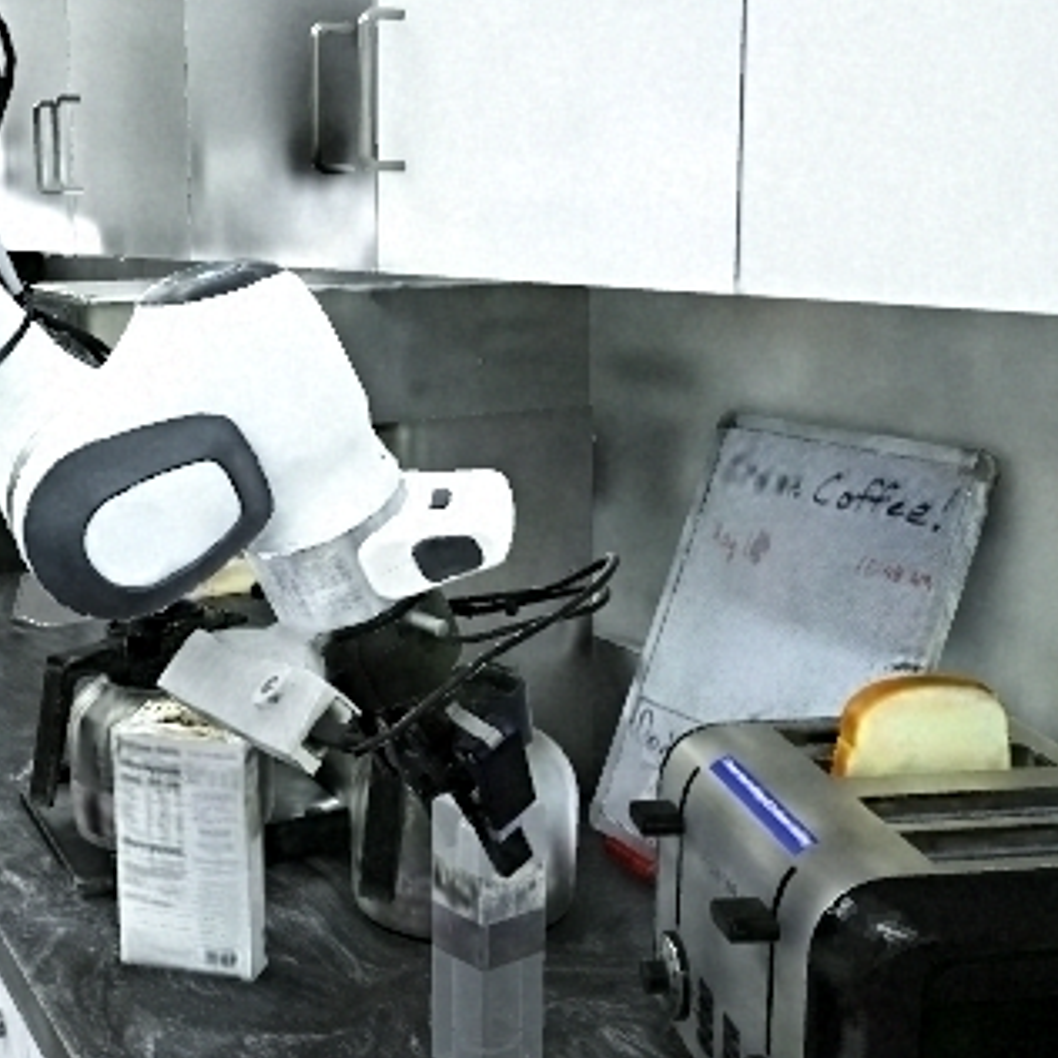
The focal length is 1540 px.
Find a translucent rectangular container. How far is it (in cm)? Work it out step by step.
Position in the image: (490, 969)
Edges: (432, 940), (545, 940)
Size in the image = 545 - 432 = 113 px
True size ≈ 6.2 cm
Distance = focal length * true size / size in the image = 1540 * 6.2 / 113 = 84.5 cm
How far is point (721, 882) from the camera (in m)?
0.83
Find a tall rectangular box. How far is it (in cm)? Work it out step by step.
Position in the image: (185, 888)
Edges: (117, 844), (263, 840)
Size in the image = sqrt((263 - 117)^2 + (844 - 840)^2) = 146 px
True size ≈ 10.0 cm
Distance = focal length * true size / size in the image = 1540 * 10.0 / 146 = 105.5 cm
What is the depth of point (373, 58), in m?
1.10
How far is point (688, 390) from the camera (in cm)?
132.2
